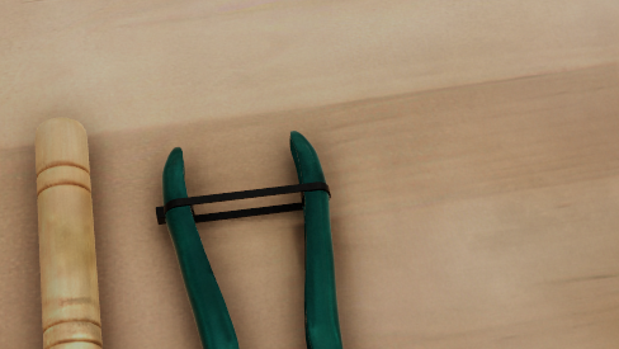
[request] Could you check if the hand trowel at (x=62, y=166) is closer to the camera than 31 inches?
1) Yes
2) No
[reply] 1)
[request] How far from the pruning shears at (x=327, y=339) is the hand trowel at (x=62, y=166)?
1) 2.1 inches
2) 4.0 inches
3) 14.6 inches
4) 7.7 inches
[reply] 2)
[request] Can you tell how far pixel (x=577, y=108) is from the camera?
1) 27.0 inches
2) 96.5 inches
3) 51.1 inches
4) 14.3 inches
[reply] 4)
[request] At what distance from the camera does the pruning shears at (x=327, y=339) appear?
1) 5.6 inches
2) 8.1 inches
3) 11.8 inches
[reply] 3)
